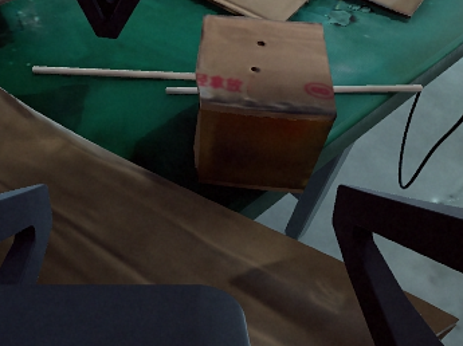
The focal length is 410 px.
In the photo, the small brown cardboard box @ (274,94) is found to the right of the gripper.
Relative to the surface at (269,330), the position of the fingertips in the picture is higher.
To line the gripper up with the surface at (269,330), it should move 32 mm right and 65 mm down.
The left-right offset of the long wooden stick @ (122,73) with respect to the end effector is 48 mm left.
